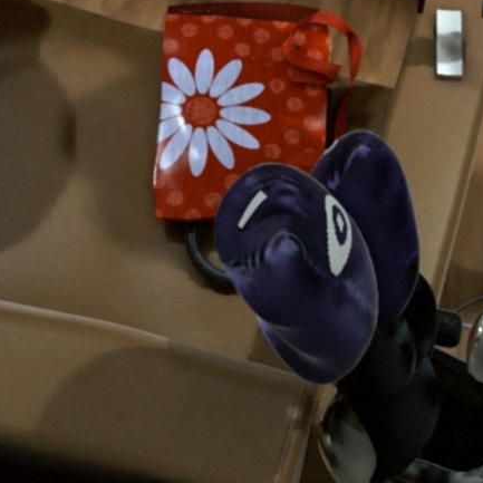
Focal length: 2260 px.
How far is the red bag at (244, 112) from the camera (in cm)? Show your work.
Real span ≈ 22.7 cm
Edge pixels: (160, 107), (346, 120)
Apparent span = √((346 - 160)² + (120 - 107)²) = 186 px
Distance from the camera = focal length · real span / apparent span = 2260 · 22.7 / 186 = 275.8 cm
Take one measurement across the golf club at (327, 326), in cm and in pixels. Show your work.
Real span ≈ 11.3 cm
Edge pixels: (279, 356), (378, 295)
Apparent span = √((378 - 279)² + (356 - 295)²) = 116 px
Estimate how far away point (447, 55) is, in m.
2.59
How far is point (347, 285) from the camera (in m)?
2.03
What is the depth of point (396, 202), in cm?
211.6
